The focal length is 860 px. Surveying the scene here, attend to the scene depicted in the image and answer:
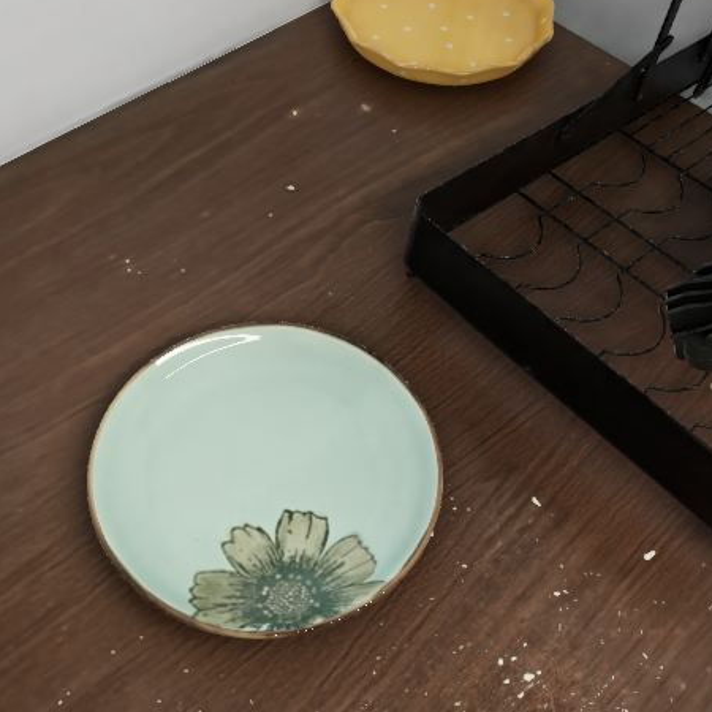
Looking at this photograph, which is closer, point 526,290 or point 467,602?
point 467,602

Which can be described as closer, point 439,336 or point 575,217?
point 439,336

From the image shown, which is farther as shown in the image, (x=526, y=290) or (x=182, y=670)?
(x=526, y=290)

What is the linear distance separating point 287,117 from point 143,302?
21.6cm

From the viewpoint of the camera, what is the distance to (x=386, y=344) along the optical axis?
571 mm

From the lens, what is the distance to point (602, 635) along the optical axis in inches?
18.42

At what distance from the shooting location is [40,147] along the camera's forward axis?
0.657 metres

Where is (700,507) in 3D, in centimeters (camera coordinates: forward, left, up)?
(48.0, -18.9, -8.3)

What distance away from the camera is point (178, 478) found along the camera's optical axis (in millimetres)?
495

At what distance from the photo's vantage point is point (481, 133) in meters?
0.700

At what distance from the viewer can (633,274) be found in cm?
59.7

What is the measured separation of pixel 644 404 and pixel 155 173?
39.3 cm

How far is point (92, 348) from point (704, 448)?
370mm

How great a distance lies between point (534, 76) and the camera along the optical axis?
74.7cm

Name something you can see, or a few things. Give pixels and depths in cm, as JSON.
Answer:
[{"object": "yellow dotted plate", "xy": [502, 8], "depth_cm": 78.3}, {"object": "black dish rack", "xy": [704, 492], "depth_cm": 47.2}, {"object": "light blue plate", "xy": [234, 462], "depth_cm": 50.3}]

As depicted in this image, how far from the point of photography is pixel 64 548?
0.474 metres

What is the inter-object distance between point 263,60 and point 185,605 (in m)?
0.483

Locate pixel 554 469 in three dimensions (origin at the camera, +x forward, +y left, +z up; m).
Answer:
(0.525, -0.120, -0.069)
